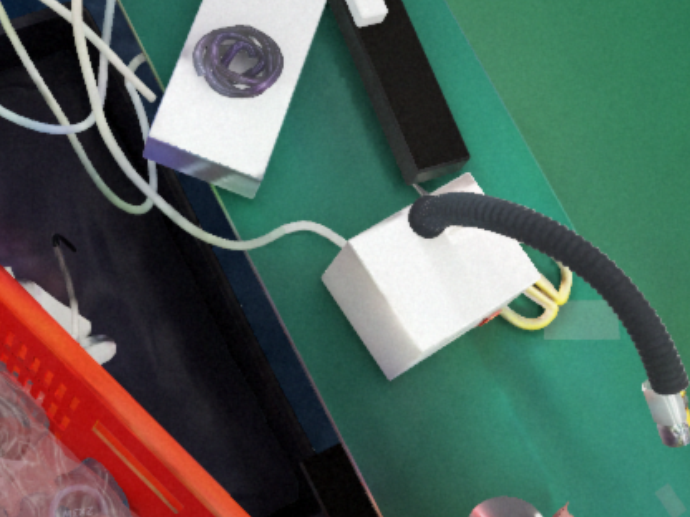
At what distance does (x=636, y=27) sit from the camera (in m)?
1.448

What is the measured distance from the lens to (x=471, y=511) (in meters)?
1.189

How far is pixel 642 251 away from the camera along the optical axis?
52.91 inches

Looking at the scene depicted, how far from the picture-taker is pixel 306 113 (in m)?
1.292

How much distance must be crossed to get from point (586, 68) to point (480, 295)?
1.306 ft

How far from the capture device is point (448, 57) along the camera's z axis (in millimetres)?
1364

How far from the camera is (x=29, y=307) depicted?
1.052 m

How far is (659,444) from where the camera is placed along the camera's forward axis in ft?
4.157

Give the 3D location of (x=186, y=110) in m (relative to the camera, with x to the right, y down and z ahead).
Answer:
(-0.157, -0.148, 1.201)

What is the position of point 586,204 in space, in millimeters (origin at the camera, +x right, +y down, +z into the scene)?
(271, -61, 1345)

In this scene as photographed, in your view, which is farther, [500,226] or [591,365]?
[591,365]

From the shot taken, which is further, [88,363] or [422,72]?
[422,72]

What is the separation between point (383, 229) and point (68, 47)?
2.644 ft

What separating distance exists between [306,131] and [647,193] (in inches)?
15.86

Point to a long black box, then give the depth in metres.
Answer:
(380, 12), 1.286 metres

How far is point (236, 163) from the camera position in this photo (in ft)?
3.921

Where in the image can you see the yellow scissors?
[546, 300]

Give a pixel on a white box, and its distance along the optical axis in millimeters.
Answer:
(412, 256), 1144 millimeters

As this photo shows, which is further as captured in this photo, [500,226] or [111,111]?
[111,111]

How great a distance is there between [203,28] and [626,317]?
1.761ft
